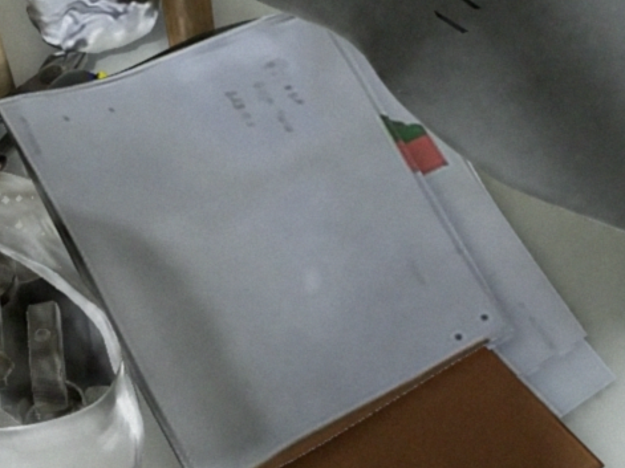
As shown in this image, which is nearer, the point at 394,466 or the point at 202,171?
the point at 394,466

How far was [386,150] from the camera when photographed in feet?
2.571

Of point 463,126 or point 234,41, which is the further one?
point 234,41

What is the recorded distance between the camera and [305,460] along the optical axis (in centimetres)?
70.0

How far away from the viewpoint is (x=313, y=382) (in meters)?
0.715

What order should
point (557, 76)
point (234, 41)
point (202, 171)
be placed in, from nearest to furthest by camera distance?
point (557, 76), point (202, 171), point (234, 41)

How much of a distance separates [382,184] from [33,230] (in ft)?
0.585

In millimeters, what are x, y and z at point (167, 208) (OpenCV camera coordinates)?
(-70, -12, 736)

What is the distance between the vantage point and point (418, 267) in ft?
2.465

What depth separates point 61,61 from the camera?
0.848 m

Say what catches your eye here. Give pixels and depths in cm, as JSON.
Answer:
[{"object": "white paper sheets", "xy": [194, 178], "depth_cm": 75.3}, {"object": "crumpled silvery-white wad", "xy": [108, 9], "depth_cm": 85.1}]

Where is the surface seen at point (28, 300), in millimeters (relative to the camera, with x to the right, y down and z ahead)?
(-143, 33, 768)

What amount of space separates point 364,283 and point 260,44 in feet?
0.490

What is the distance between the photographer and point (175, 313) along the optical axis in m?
0.710

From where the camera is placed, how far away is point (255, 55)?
804 millimetres

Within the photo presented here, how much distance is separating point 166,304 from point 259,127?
119 mm

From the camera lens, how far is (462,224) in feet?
2.532

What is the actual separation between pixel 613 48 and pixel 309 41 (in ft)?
1.190
